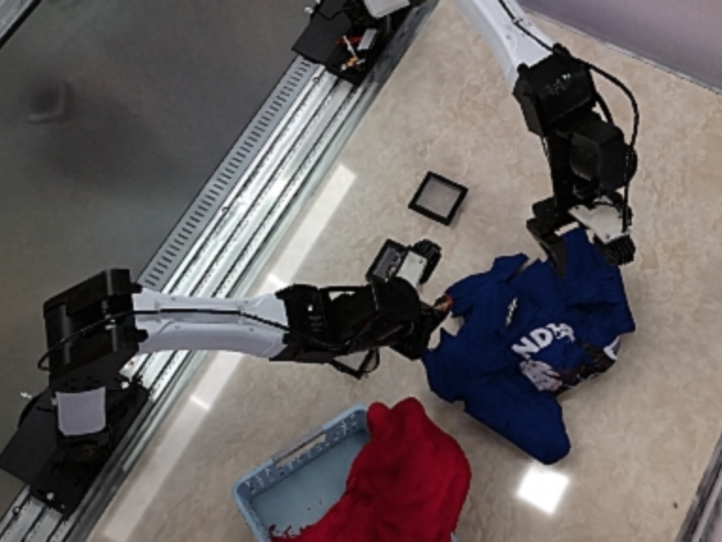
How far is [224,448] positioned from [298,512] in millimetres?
139

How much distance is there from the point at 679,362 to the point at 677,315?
2.86 inches

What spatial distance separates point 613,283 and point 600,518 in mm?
327

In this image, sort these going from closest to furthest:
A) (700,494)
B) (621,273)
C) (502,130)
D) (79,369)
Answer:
(79,369), (700,494), (621,273), (502,130)

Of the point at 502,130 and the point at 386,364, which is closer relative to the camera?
the point at 386,364

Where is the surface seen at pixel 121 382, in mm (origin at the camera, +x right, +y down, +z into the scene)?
(-342, 160, 1400)

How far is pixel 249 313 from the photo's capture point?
107.4 cm

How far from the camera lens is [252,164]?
5.091ft

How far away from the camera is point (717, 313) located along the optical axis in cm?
141.7

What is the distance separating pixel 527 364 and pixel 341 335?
0.35 m

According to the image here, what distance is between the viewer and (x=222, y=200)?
153.0 cm

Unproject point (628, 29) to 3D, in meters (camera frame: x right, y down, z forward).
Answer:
(0.456, -0.411, 1.644)

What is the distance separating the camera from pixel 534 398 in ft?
4.44

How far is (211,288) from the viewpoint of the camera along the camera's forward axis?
146.9 cm

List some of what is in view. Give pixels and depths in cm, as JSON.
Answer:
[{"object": "blue garment", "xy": [583, 339], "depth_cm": 134.2}]

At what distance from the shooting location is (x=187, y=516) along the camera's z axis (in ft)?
4.38

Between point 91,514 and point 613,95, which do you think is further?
point 613,95

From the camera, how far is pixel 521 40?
45.41 inches
